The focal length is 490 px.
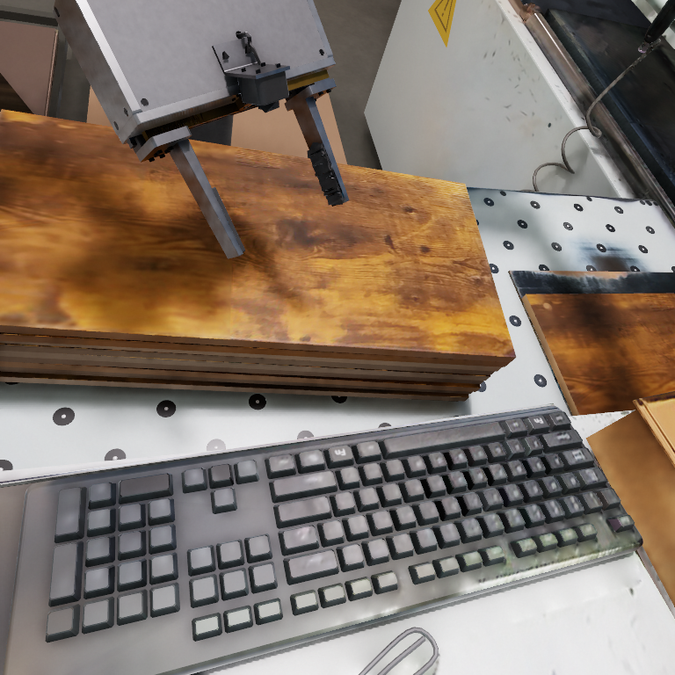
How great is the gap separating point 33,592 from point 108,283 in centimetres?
26.1

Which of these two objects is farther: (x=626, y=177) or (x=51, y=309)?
(x=626, y=177)

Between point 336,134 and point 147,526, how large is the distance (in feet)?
6.883

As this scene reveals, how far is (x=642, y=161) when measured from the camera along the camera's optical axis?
1.104 m

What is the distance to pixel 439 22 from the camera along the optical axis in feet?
5.767

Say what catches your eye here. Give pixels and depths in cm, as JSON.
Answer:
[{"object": "black keyboard", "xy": [243, 523], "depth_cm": 34.7}, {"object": "stacked wood panel", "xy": [283, 388], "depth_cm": 55.9}]

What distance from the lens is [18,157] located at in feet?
1.656

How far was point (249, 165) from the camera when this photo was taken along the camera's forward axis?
0.585 m

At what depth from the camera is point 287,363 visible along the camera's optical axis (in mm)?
515

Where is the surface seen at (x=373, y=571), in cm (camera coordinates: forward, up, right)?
(34.1, -16.3, 2.5)

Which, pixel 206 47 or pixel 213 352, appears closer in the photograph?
pixel 206 47

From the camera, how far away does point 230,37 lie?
0.324 m

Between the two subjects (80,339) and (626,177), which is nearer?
(80,339)

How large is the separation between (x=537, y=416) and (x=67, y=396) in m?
0.472

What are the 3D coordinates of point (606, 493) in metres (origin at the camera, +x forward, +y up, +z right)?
(0.408, -0.129, 0.223)

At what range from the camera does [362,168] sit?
0.636 meters

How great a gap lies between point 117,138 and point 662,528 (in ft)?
2.225

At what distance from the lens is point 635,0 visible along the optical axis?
1023mm
